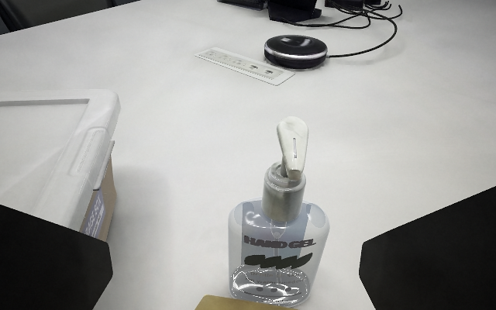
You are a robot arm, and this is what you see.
Sideways, where's pixel [445, 175] compared to the fingertips? Close to 26.1 cm to the right.
How far left or right of the fingertips is pixel [253, 163]? From here, 1.0 cm to the right.
what's the side-to-side gap from the fingers to pixel [204, 154] 5.5 cm to the left or so.
Forward gap along the tool axis between gripper tips and pixel [445, 175]? Roughly 30.0 cm ahead of the tips.
